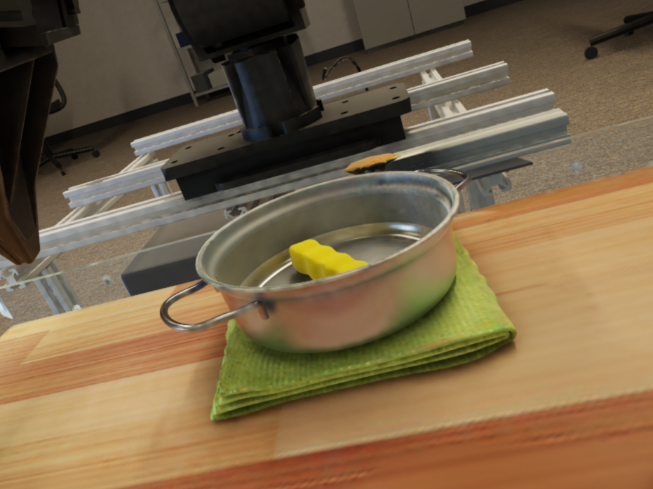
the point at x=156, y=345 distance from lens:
24.2 centimeters.
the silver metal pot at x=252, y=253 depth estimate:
23.7 centimeters.
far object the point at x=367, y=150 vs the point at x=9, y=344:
The point at x=367, y=150.
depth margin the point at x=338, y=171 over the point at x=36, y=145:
23.0 centimeters.
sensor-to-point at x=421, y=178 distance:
22.2 centimeters.
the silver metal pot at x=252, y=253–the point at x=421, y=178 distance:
7.8 centimeters.
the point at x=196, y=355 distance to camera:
22.5 centimeters.
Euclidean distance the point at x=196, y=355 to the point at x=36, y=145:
9.9 centimeters.
